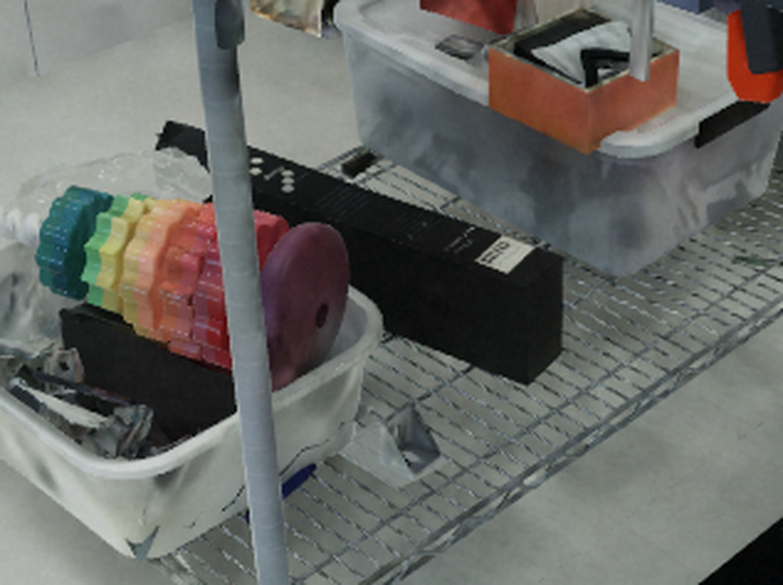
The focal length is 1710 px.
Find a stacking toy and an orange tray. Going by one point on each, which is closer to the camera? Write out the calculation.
Stacking toy: pixel (134, 250), depth ≈ 141.0 cm
Orange tray: pixel (534, 67), depth ≈ 162.9 cm
Comparison: 141.0 < 162.9
Closer to the camera: stacking toy
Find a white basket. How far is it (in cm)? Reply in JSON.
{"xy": [149, 477], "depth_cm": 135.9}
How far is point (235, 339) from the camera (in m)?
1.18
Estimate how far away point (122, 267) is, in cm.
143.9
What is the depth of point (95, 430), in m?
1.39
